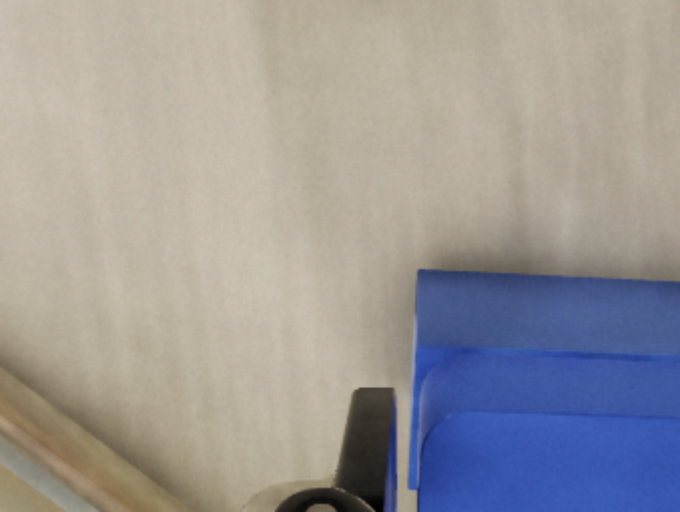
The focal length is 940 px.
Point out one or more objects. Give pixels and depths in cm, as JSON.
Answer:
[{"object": "blue toy block", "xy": [540, 438], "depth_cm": 15.5}]

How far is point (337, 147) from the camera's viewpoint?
201 millimetres

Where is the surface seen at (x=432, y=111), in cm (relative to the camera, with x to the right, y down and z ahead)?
(1.9, -3.0, 19.7)

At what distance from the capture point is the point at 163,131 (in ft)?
0.667

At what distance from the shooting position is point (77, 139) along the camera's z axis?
0.206m

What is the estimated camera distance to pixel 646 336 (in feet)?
0.584

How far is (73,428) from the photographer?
0.226m

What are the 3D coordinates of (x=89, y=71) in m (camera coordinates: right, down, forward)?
(-0.051, -0.038, 0.200)

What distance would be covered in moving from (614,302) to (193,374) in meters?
0.096

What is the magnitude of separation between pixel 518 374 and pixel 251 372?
7.6cm

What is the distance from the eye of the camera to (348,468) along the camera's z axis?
0.425 feet

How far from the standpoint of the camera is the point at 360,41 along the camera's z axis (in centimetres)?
19.3

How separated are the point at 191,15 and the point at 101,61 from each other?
2.1cm

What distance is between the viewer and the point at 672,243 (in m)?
0.203
